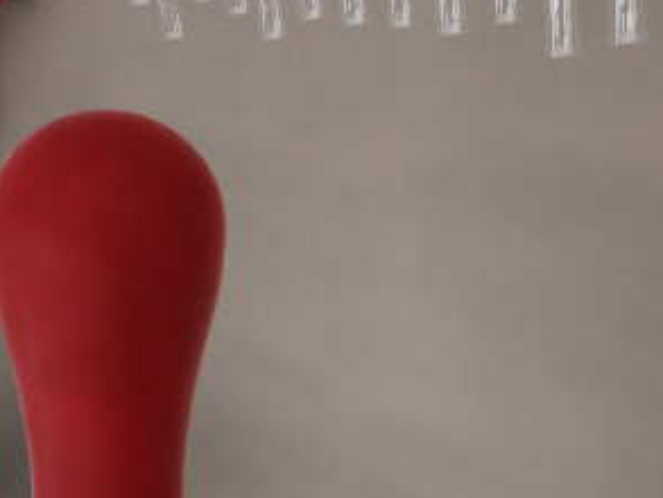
Between the dropper near x=143, y=229 and the spot at pixel x=431, y=71, the one lying at greater depth is the spot at pixel x=431, y=71.
Relative to the camera, the spot at pixel x=657, y=458 sits at a depth of 158 millimetres.
From where the picture was taken, the spot at pixel x=279, y=130 is about 191 millimetres away.
Measured from the camera, the farther of the spot at pixel x=114, y=200 and the spot at pixel x=202, y=374 is the spot at pixel x=202, y=374.
The estimated distance from the spot at pixel x=431, y=71 to the dropper near x=143, y=229 is 91 millimetres.
The camera is separated from the spot at pixel x=326, y=333 by 193 millimetres.
From where the picture was taken, the spot at pixel x=360, y=381 is about 190 millimetres away.
A straight line from the spot at pixel x=202, y=374 to the spot at pixel x=114, y=200 would be 137 millimetres long.
